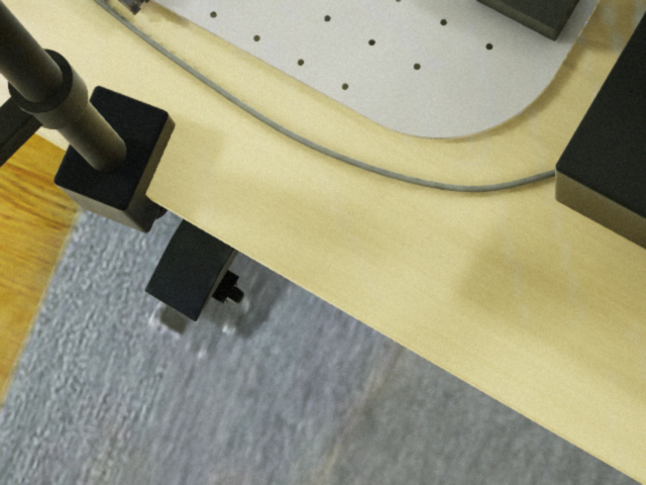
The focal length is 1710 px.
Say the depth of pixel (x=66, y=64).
Approximately 42.0 inches.

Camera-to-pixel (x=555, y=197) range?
Depth: 47.5 inches.

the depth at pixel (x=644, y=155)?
It's about 44.0 inches away.

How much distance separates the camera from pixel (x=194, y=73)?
49.8 inches, roughly.

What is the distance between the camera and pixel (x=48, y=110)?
Roughly 41.8 inches from the viewpoint.

